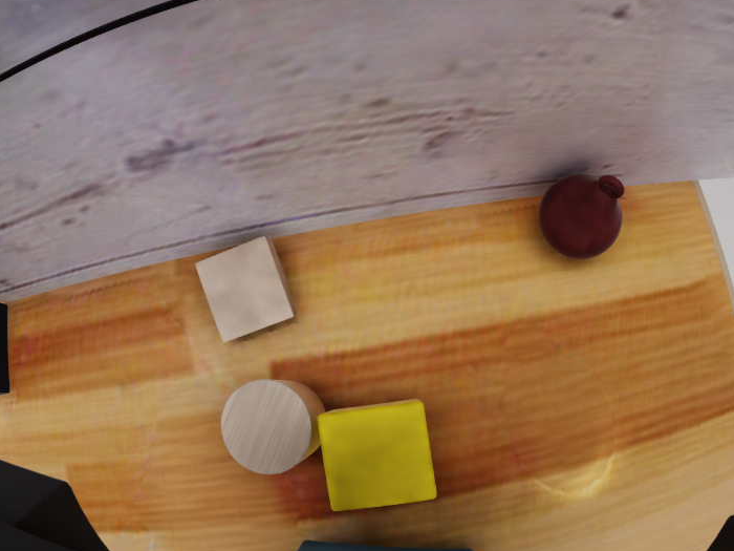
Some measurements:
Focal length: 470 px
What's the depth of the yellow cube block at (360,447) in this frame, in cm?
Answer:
~13.5 cm.
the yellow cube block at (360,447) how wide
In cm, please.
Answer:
~3.2 cm.
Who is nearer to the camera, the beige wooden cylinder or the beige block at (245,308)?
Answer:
The beige wooden cylinder.
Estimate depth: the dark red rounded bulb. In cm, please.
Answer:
~15.3 cm.
